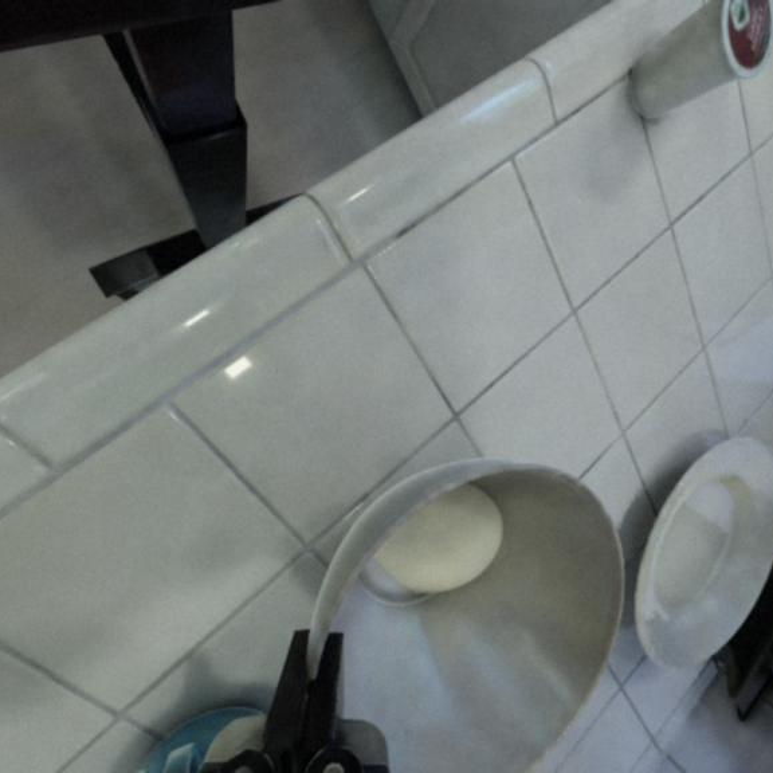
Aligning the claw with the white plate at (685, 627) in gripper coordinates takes 30.4 cm right and 12.1 cm down.
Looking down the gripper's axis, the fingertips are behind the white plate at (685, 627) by 19.3 cm.
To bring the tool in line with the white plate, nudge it right.
